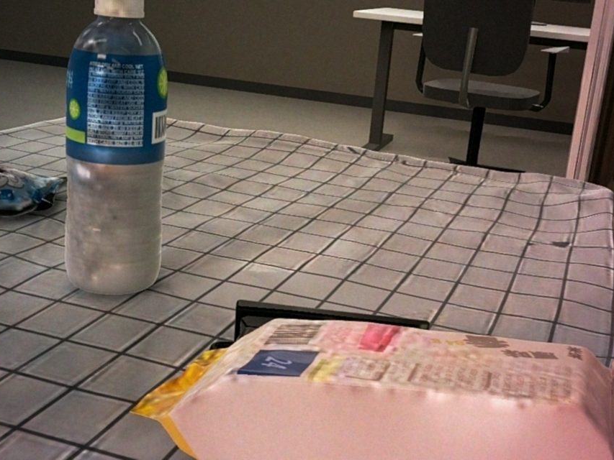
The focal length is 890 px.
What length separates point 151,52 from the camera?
1.843 ft

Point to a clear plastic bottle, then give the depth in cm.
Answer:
[111,167], 56.4 cm

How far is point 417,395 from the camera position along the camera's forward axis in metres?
0.387

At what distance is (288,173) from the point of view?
983mm

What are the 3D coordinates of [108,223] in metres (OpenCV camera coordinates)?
(-0.129, -0.004, 0.576)

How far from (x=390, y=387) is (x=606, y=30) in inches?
31.89

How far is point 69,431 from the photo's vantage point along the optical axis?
1.408ft

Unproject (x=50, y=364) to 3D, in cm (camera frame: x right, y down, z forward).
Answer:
(-14.3, 7.5, 49.6)

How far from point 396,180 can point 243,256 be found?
0.334 metres

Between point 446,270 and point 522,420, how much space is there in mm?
325

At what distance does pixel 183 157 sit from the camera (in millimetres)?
1011

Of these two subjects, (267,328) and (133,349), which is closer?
(267,328)

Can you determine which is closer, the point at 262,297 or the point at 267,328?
the point at 267,328

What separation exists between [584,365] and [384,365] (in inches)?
3.99

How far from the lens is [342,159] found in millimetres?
1051

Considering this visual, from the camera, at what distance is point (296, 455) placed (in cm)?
39.4

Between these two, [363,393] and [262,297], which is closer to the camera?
[363,393]

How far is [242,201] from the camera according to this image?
858 millimetres
